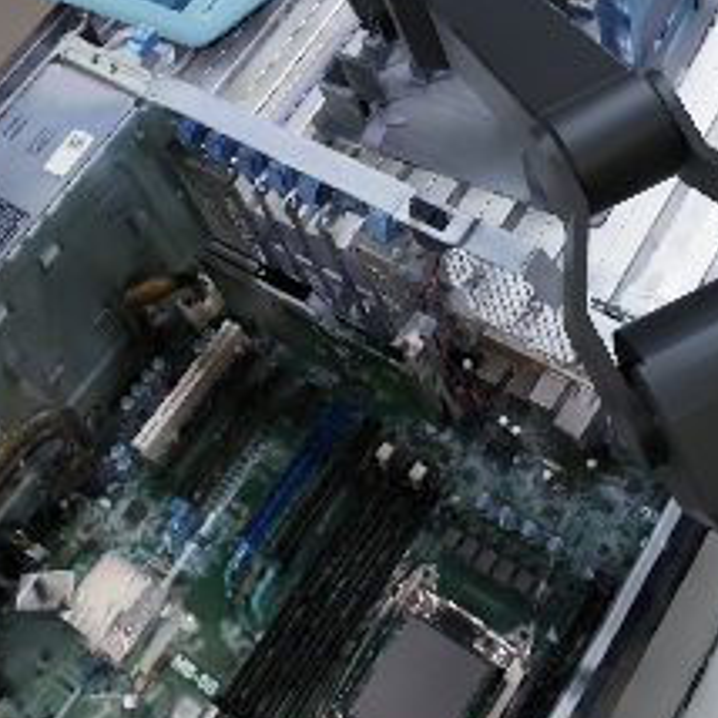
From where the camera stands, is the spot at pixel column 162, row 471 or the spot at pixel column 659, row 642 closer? The spot at pixel column 659, row 642.
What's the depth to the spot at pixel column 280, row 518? 652 mm.
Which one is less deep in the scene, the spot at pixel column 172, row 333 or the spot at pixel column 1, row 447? The spot at pixel column 1, row 447.
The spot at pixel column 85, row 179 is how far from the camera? 602 mm.
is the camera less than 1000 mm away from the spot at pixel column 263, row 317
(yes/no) Yes.
